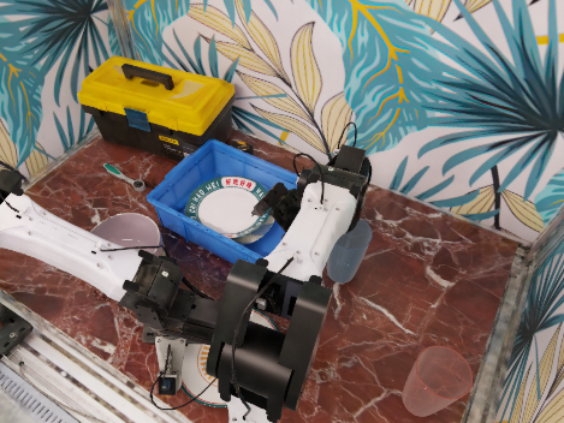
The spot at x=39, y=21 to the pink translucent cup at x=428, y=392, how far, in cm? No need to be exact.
114 cm
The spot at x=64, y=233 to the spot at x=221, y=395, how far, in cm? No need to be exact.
29 cm
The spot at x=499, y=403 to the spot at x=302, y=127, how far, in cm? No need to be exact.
77 cm
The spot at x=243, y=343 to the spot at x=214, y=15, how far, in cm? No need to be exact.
92 cm
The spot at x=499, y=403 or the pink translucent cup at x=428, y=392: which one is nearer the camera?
the pink translucent cup at x=428, y=392
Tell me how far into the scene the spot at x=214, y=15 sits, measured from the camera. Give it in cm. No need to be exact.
106 cm
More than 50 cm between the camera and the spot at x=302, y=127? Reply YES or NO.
YES
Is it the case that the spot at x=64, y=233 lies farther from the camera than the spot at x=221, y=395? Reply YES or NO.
YES
